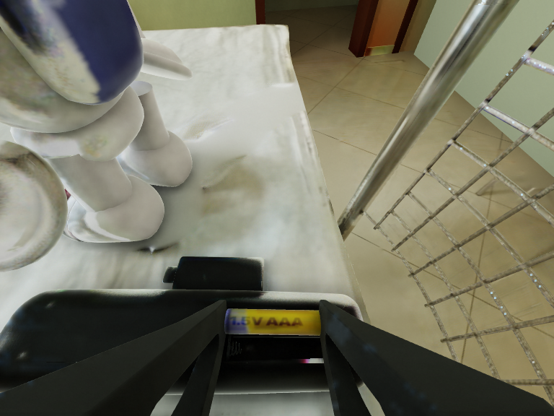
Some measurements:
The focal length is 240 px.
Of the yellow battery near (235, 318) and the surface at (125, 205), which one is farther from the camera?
The surface at (125, 205) is further away.

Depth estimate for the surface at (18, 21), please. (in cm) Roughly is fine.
I'd estimate 7 cm.

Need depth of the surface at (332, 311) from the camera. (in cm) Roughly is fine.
That's 8 cm.

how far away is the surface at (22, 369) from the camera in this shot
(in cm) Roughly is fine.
The camera is 10 cm from the surface at (22, 369).

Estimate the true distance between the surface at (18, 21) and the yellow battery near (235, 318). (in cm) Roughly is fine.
My estimate is 12 cm.

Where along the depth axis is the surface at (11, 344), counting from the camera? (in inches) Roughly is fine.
Estimated at 4 in.

